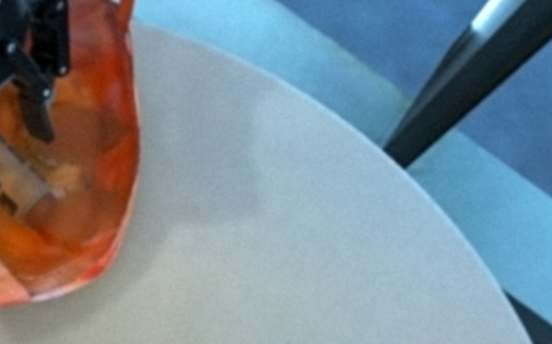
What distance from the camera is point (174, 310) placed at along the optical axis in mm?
806

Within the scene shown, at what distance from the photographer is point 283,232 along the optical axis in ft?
2.77

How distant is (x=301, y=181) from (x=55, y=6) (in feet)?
0.86

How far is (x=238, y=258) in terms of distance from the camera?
0.83 metres

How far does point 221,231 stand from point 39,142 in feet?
0.51

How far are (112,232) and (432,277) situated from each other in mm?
259

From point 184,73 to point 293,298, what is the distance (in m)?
0.20

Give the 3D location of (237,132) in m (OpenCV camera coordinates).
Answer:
(-0.031, -0.032, 0.861)

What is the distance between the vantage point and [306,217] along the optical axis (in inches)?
33.56

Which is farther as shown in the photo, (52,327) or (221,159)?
(221,159)

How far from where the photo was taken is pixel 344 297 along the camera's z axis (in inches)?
33.07

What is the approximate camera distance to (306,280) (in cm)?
83.7

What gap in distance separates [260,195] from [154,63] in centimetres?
13.6

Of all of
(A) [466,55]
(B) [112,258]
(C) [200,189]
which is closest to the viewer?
(B) [112,258]

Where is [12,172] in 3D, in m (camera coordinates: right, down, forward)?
(-0.189, 0.000, 0.764)

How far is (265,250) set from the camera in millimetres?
837

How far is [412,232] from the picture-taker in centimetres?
86.9

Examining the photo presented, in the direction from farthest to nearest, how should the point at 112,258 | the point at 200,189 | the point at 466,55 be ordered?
the point at 466,55, the point at 200,189, the point at 112,258

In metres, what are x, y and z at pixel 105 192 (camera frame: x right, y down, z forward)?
(-0.129, 0.016, 0.810)

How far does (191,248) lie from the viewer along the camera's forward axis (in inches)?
32.42

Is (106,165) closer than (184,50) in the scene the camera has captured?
Yes

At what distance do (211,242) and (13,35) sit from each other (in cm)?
24.1

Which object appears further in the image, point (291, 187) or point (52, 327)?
point (291, 187)
